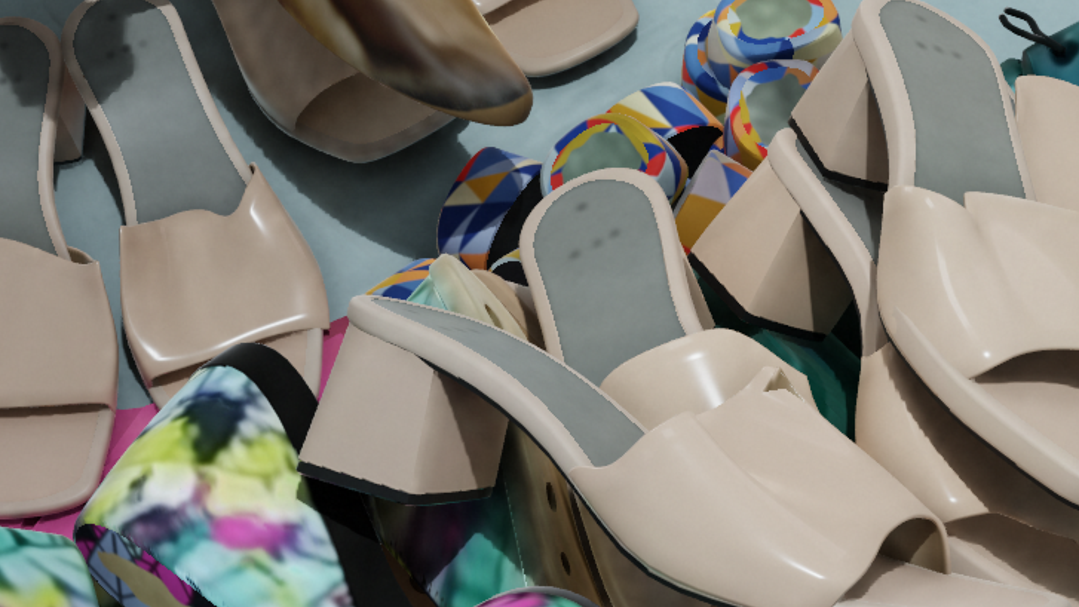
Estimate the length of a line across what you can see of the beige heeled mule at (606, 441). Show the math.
Real span ≈ 19.4 cm
Opposite edges: (337, 356), (949, 550)
Span in pixels = √((949 - 337)² + (550 - 356)²) = 642 px
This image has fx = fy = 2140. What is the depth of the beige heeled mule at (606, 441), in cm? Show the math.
Distance = focal length · real span / span in pixels = 2140 · 19.4 / 642 = 64.7 cm
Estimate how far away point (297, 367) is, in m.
0.955
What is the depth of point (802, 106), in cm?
78.5
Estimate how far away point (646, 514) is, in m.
0.587
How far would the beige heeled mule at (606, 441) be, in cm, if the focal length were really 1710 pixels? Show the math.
Distance = focal length · real span / span in pixels = 1710 · 19.4 / 642 = 51.7 cm
